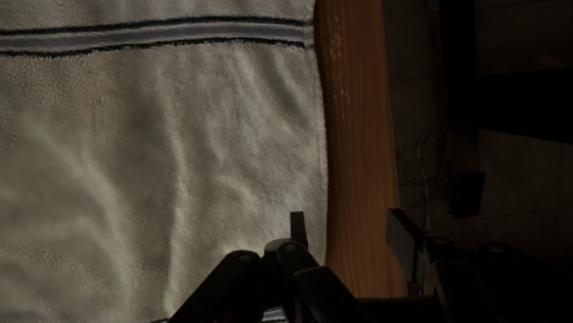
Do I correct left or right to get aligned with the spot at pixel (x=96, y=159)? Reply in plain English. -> Left.
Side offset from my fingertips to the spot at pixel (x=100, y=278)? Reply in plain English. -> Looks like 184 millimetres to the left.
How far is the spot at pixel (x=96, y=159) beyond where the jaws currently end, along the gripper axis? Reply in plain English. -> 44 millimetres along the approach axis.
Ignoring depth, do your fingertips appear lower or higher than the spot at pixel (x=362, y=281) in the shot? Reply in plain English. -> In the shot, the fingertips appear higher than the spot at pixel (x=362, y=281).
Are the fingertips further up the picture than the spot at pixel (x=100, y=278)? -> Yes.
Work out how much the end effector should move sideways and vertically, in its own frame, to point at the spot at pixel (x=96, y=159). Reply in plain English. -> You'd move 160 millimetres to the left and 28 millimetres up.
